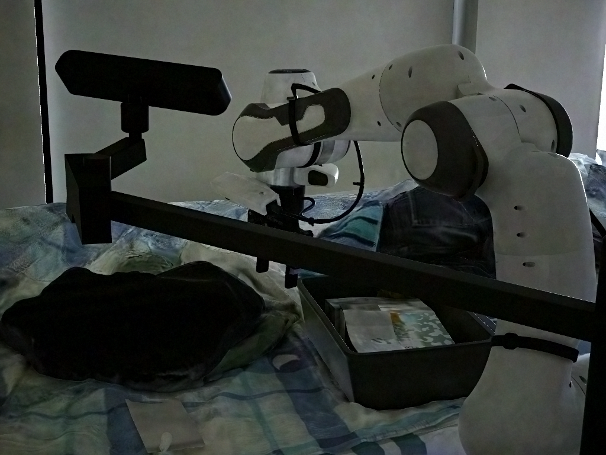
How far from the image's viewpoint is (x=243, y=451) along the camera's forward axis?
4.971ft

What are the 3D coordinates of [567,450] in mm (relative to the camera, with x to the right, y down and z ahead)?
(292, 246, 1174)

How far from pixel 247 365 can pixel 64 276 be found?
0.395 metres

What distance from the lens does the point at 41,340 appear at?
1.712 m

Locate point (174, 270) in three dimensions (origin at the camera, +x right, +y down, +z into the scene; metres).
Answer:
(-0.228, 0.076, 1.894)

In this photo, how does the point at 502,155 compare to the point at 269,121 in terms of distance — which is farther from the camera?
the point at 269,121

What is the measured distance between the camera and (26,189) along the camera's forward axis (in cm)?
262.5

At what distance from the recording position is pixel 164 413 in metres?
1.596

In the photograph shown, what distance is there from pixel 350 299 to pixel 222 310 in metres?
0.281

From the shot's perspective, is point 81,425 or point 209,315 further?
point 209,315

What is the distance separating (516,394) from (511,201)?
0.687 ft

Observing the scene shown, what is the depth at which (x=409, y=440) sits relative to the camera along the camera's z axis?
154.2 centimetres

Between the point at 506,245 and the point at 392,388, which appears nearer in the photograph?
the point at 506,245

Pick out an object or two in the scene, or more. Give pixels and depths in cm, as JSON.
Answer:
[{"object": "card", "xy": [178, 422], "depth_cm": 156.3}]

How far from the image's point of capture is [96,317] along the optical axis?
67.47 inches

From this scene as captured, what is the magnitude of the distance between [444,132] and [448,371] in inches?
23.08

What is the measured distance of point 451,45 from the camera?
1293 millimetres

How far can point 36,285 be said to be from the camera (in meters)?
2.096
